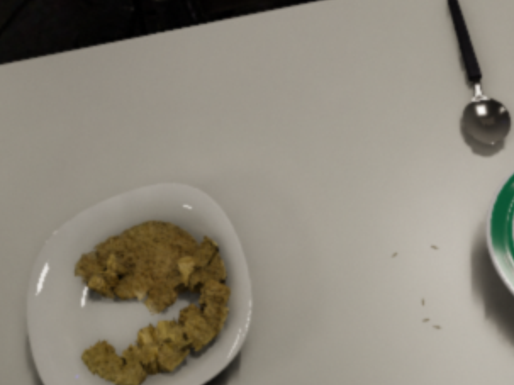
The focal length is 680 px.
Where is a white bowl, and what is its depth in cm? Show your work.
Pixel: (58, 292)
Edges: (29, 337), (247, 264)
Apparent span = sqrt((247 - 29)**2 + (337 - 264)**2) = 230 px
Real span ~ 21.2 cm
Distance = focal length * real span / apparent span = 680 * 21.2 / 230 = 62.7 cm
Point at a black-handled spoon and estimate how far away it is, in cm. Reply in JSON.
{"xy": [484, 112], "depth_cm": 63.5}
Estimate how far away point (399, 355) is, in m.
0.55
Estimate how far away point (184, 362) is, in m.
0.59
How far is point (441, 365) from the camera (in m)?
0.54
